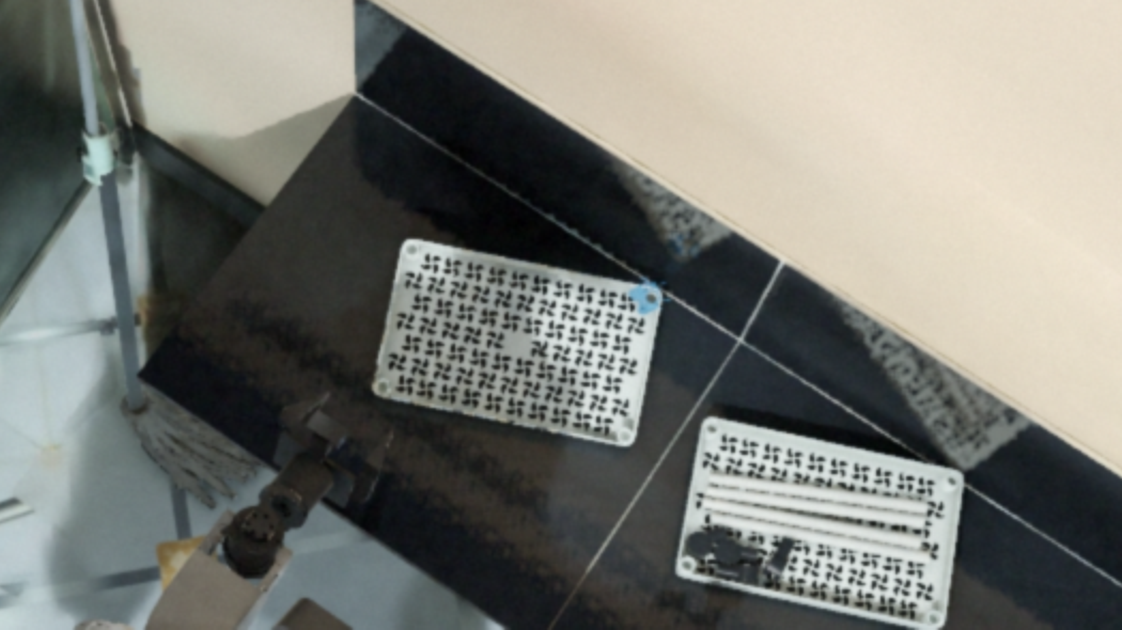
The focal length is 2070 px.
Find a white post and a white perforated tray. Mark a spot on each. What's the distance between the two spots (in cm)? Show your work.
White post: at (896, 537), depth ≈ 254.7 cm
White perforated tray: at (618, 432), depth ≈ 255.8 cm
Gap in the image plane ≈ 36.5 cm
Depth gap = 255.8 - 254.7 = 1.1 cm
Total distance = √(gap in the image plane² + depth gap²) = √(36.5² + 1.1²) = 36.5 cm
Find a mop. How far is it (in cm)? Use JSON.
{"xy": [148, 415], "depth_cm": 330.2}
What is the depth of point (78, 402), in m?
3.415
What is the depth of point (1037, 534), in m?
2.587
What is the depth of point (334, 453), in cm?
256.3
